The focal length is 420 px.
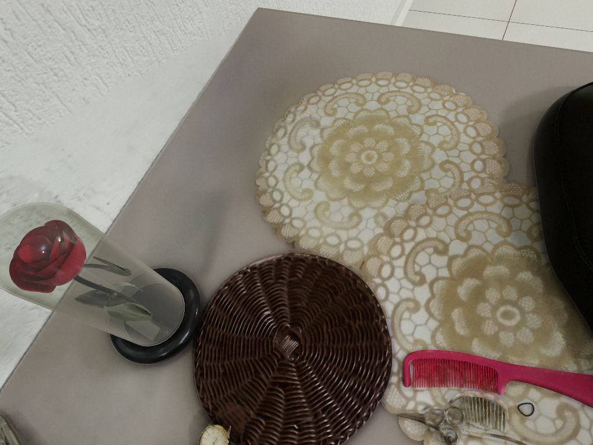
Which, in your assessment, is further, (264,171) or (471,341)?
(264,171)

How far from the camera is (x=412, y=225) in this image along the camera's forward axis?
0.575 meters

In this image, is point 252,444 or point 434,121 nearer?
point 252,444

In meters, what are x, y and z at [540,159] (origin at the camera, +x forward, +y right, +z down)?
(0.556, 0.320, -0.083)

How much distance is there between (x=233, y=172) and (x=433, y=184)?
0.308m

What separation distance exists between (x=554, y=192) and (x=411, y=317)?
0.752 ft

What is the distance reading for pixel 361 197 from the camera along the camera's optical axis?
611 mm

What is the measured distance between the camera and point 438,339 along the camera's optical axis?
0.503 m

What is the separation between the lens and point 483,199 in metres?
0.573

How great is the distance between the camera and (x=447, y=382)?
0.478 m

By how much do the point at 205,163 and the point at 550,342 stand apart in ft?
1.785

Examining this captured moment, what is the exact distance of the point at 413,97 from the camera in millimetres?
677

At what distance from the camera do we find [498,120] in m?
0.629

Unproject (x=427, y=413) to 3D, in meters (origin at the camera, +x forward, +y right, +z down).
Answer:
(0.467, 0.145, 0.211)

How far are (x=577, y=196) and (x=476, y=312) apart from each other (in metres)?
0.172

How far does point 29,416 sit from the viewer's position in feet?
1.834

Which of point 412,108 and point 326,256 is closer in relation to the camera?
point 326,256
